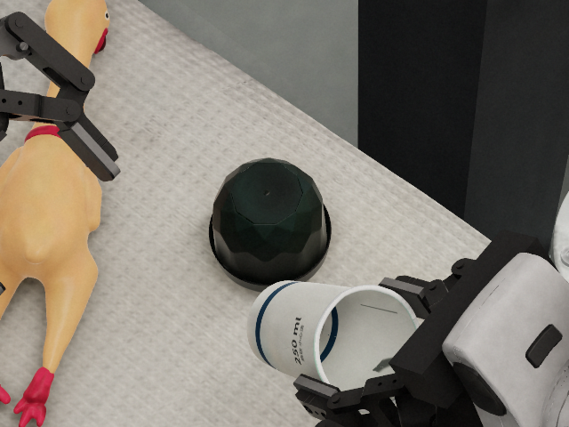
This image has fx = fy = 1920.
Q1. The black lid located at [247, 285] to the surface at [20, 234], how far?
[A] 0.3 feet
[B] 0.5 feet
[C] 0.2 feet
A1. B

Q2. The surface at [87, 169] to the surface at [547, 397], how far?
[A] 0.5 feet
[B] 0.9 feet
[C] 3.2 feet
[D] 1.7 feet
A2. D

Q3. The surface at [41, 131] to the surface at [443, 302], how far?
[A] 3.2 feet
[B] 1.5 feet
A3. B

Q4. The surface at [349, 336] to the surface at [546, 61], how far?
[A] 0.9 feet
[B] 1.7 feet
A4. B

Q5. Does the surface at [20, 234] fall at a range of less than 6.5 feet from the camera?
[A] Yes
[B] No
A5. A

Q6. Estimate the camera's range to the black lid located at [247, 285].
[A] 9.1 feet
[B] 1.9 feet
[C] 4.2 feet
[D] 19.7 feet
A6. C

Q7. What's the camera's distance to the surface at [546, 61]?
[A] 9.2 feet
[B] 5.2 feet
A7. B

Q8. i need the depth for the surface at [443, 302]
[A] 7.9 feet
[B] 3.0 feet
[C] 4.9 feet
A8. B

